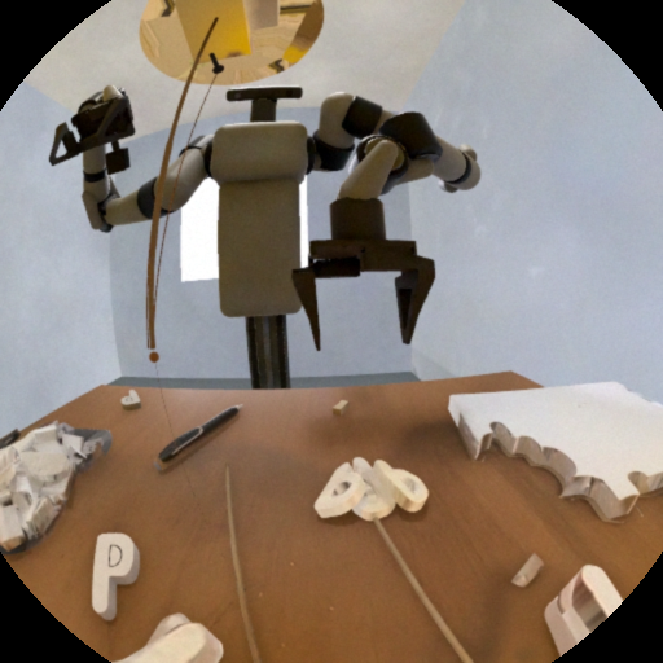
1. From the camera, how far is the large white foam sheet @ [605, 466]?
11.9 centimeters
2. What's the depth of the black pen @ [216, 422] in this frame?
26.5 centimeters
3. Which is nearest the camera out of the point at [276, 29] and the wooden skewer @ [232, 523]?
The point at [276, 29]
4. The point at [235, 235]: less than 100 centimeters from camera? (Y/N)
Y
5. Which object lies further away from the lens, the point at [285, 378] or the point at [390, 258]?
The point at [285, 378]
